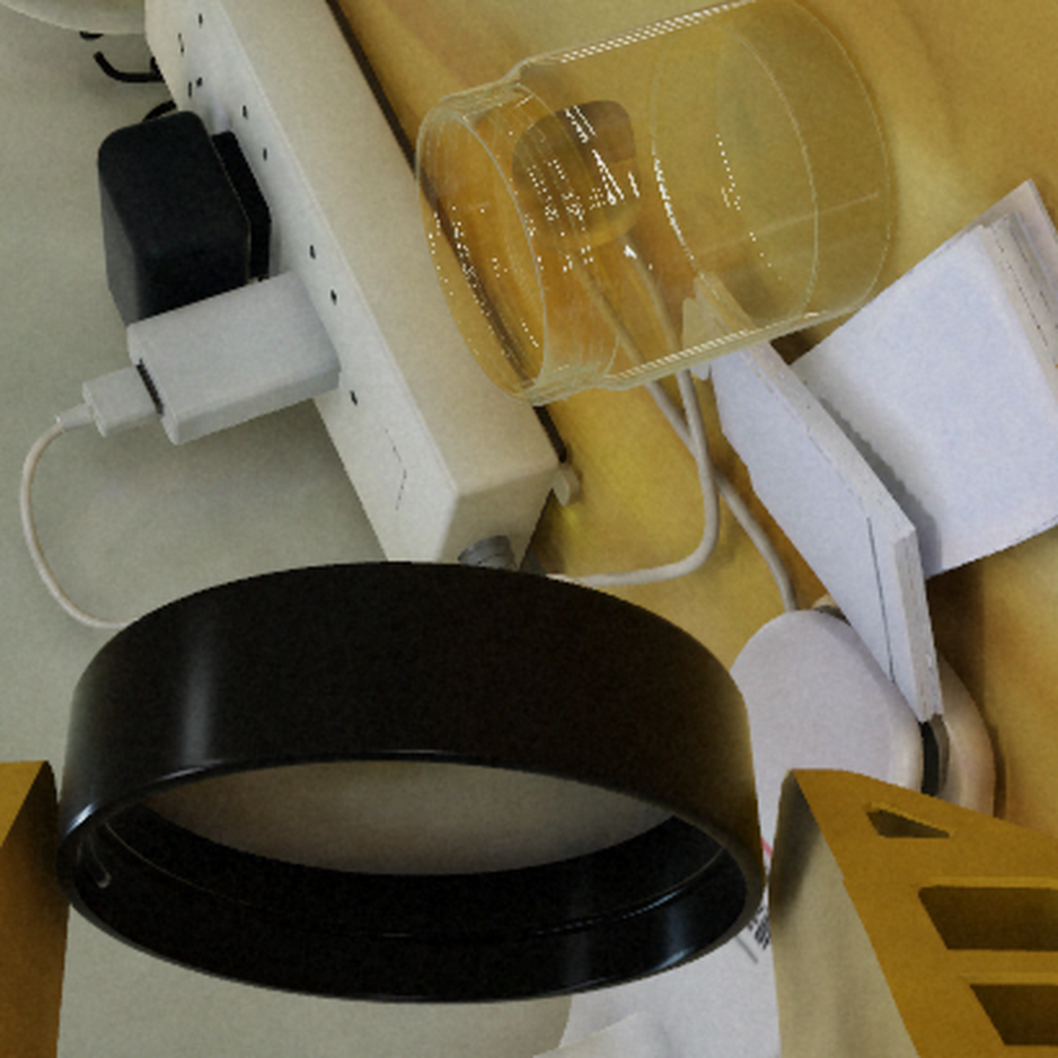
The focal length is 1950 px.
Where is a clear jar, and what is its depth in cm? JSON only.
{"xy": [554, 223], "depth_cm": 25.6}
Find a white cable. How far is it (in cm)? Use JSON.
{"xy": [686, 433], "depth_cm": 35.8}
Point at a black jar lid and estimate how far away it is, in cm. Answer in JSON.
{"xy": [208, 803], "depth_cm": 14.7}
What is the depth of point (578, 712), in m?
0.12
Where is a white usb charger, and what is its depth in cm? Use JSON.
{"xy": [293, 363], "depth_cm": 46.1}
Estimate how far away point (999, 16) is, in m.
0.24
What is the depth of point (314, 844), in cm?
15.4
